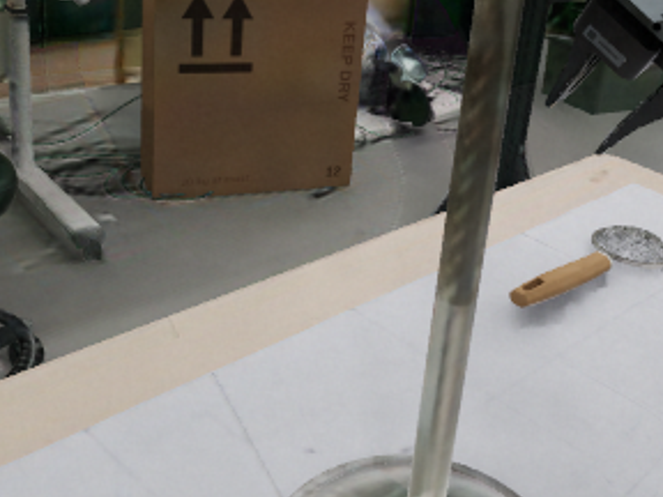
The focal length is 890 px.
> The spot at (166, 109) or the round metal mesh strainer at (523, 297), which one's closer?
the round metal mesh strainer at (523, 297)
> The spot at (406, 484) or the tall carton at (233, 3): which one is nearer the camera?
the spot at (406, 484)
> Of the two, the spot at (31, 355) and the spot at (176, 150), which one is farther back?
the spot at (176, 150)
> In this picture, how far from the camera is the spot at (521, 302)?
approximately 0.63 m
> how far away is the spot at (438, 373) from the camera in this shot
approximately 0.38 m
> Give me the depth of the spot at (300, 178).
approximately 2.30 m
